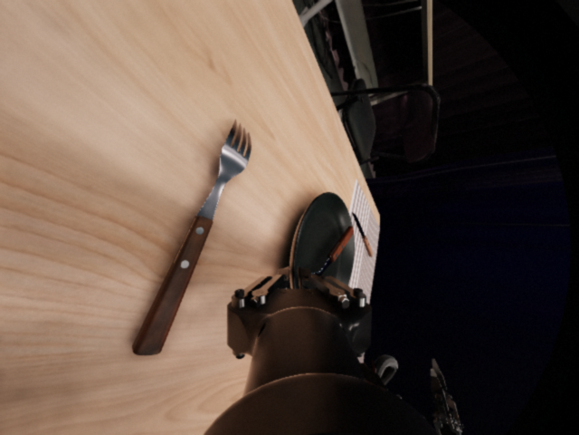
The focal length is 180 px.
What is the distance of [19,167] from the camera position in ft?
0.29

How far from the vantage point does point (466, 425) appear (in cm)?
82.0

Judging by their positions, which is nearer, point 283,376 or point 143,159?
point 283,376

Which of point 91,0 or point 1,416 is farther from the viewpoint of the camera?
point 91,0

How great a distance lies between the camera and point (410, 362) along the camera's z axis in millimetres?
1016

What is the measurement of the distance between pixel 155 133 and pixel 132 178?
37mm

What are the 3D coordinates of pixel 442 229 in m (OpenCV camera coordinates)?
(1.080, 0.086, 1.269)

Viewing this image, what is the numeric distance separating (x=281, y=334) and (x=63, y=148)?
150 mm

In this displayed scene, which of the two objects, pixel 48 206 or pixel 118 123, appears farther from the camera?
pixel 118 123

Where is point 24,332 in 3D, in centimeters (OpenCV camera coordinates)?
(-13.2, 5.7, 9.0)

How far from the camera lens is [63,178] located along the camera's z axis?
99 millimetres

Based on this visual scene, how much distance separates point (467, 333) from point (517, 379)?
0.661 feet

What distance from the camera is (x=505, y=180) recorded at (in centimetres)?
105.7

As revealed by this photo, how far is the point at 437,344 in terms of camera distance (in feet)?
3.23

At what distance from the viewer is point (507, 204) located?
44.63 inches

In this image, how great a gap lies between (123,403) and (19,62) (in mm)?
202

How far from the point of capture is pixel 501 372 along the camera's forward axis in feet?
2.73
